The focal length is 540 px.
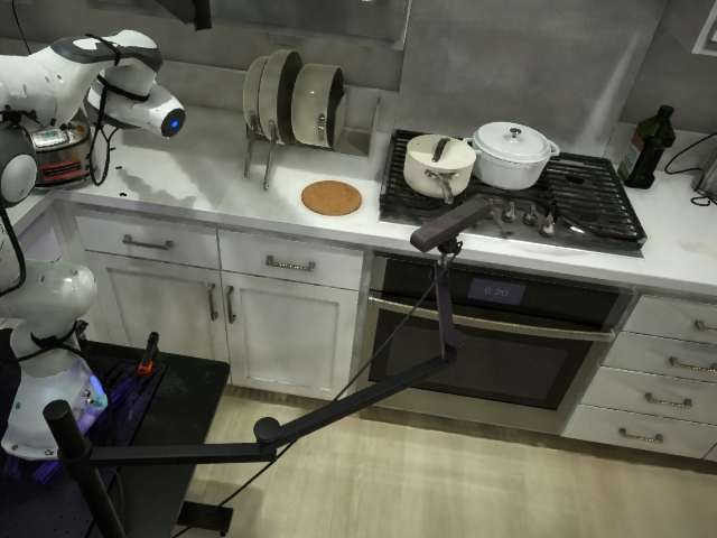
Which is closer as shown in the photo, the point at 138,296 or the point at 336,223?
the point at 336,223

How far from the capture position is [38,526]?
104.0 cm

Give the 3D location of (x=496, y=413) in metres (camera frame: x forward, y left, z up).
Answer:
(1.988, -0.505, -0.526)

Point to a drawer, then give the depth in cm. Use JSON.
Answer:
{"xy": [645, 392], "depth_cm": 183.1}

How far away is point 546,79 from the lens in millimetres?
1826

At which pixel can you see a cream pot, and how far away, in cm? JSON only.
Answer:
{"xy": [454, 179], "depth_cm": 156.1}

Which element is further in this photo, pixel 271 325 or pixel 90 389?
pixel 271 325

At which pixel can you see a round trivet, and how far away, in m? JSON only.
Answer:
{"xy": [332, 205], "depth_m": 1.611}

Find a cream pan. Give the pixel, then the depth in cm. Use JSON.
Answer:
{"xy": [287, 65], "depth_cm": 186.6}

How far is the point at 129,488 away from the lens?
1.125 metres

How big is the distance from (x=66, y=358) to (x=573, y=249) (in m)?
1.310

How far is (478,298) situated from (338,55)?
37.95 inches

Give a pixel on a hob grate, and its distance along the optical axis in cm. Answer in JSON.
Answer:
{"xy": [406, 135], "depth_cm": 193.6}

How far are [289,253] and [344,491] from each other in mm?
900

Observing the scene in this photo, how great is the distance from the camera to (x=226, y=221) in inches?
61.69

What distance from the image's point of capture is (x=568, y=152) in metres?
1.982

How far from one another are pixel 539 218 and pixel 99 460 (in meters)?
1.371

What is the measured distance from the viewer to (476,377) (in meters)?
1.875

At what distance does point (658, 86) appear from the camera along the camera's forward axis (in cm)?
181.7

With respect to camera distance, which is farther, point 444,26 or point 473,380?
point 473,380

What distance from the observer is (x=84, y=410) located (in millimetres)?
1177

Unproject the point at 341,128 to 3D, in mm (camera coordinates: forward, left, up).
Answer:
(1954, 62, 505)
